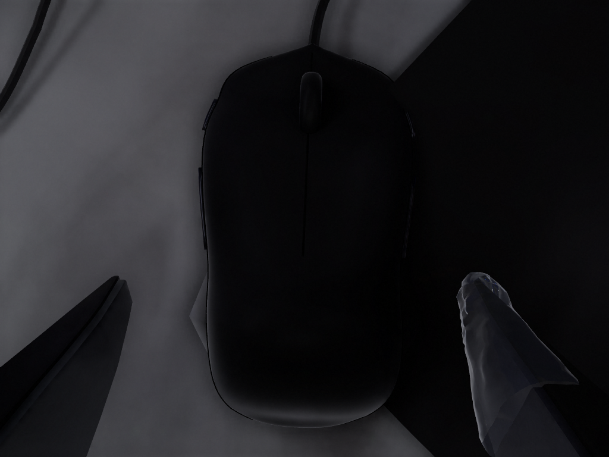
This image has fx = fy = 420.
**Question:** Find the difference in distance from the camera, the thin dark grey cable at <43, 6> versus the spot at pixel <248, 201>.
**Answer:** About 2.4 cm.

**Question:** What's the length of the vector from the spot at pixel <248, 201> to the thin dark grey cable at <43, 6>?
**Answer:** Somewhere around 9.8 cm.

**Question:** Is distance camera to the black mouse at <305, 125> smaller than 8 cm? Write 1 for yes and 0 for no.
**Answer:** 0

